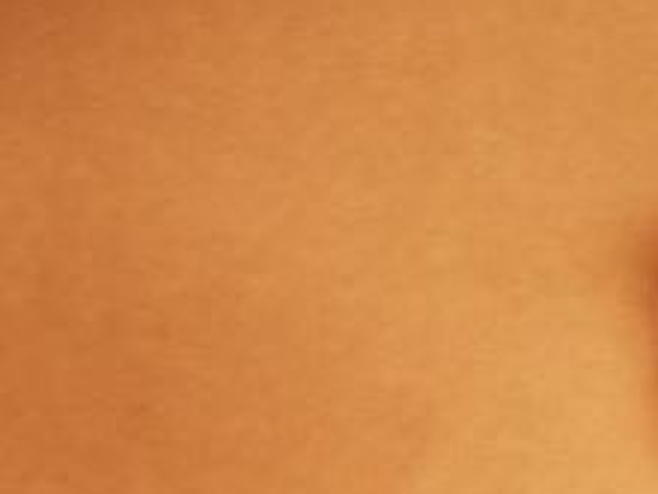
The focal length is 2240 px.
Query: What's the distance to point x=320, y=212 from the camera position? In cm, please.
Result: approximately 30.7 centimetres
Query: hey which is further back, point x=513, y=99 or point x=451, y=492
Result: point x=513, y=99
Query: Give me the depth of point x=314, y=40. In cm, please.
Result: approximately 33.4 centimetres
Query: Report the depth value at point x=197, y=266. In cm, please.
Result: approximately 30.3 centimetres
Query: Estimate the distance between the camera and point x=510, y=177. In cm, please.
Result: approximately 30.8 centimetres
